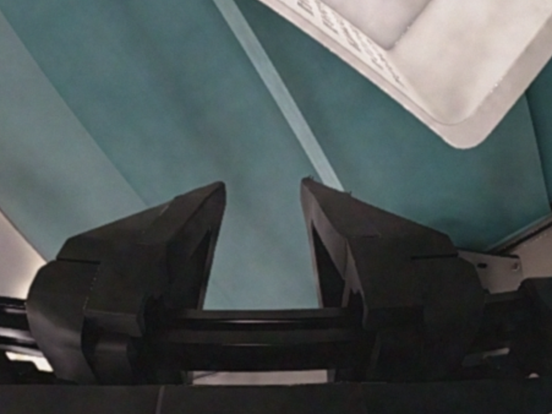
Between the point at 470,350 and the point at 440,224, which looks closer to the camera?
the point at 470,350

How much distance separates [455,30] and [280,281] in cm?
27.6

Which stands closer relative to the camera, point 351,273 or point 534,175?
point 351,273

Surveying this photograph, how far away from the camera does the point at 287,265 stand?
403 millimetres

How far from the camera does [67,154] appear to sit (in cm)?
33.3

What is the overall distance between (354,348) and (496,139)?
0.321 metres

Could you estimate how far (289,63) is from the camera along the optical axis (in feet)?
0.985

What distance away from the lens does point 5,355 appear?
9.0 cm

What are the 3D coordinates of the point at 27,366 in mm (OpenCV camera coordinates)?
(-69, 46, 101)

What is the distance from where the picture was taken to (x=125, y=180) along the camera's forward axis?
34.8cm

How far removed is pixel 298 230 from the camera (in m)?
0.381

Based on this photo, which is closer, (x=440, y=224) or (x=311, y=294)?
(x=440, y=224)

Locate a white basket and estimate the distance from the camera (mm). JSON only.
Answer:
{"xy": [462, 30], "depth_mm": 227}

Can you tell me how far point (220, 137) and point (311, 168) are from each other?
0.077 metres

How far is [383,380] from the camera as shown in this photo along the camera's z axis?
7.7 centimetres

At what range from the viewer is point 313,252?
14.1cm

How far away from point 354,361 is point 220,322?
29 millimetres

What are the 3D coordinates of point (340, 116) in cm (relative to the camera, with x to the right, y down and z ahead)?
(5.0, -6.9, 32.4)
